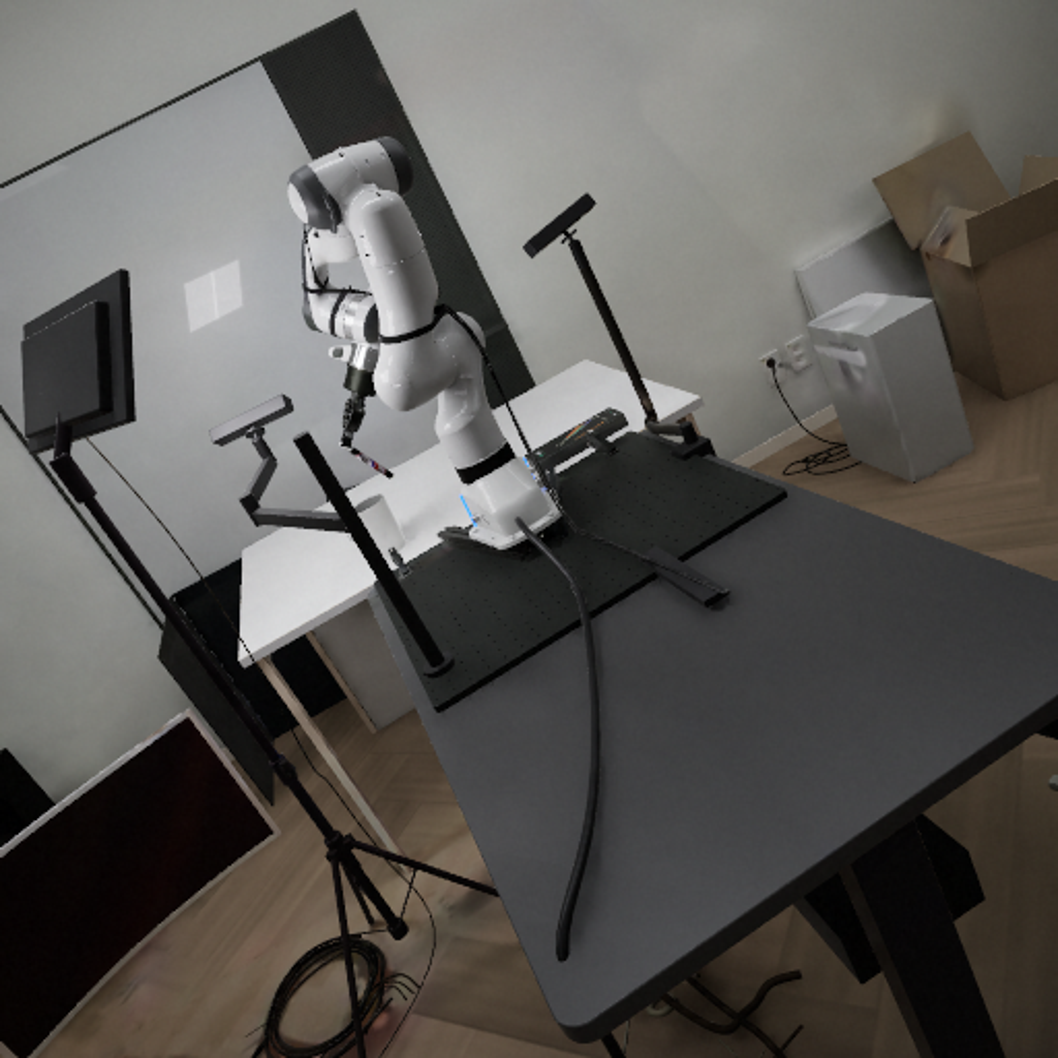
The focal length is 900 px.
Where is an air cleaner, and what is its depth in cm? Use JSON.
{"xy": [891, 352], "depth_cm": 259.4}
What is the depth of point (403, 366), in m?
1.525
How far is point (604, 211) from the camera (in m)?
2.968
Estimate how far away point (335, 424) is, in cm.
294.3
